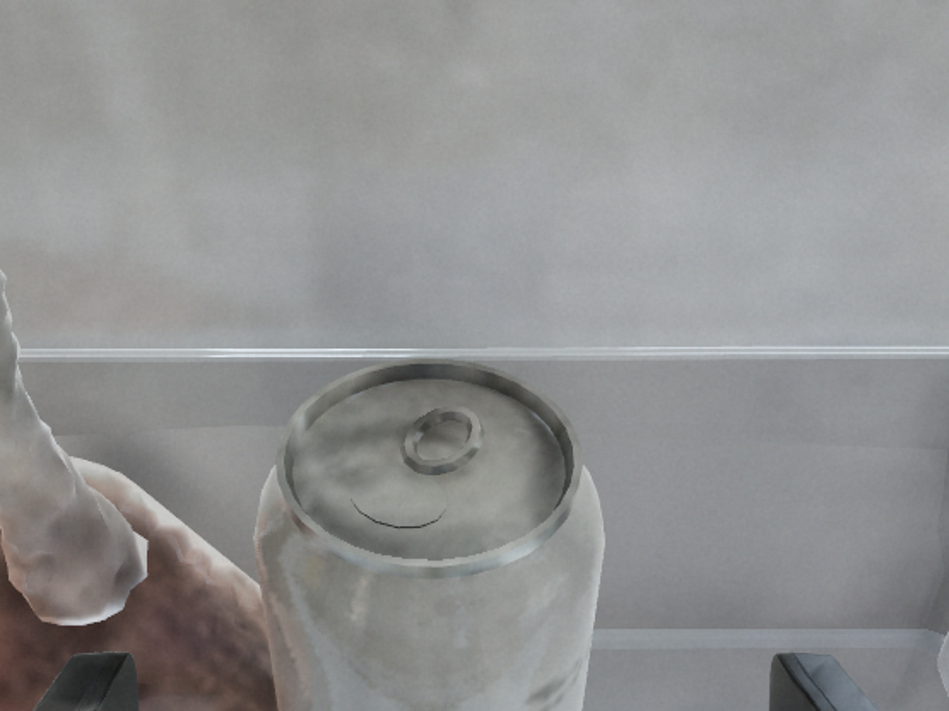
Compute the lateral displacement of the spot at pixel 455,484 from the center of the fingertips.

right by 0.1 in

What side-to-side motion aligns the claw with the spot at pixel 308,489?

left by 0.9 in

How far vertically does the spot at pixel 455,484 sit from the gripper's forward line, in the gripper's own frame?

up by 0.6 in

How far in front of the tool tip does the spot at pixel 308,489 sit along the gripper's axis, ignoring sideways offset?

approximately 2.5 in

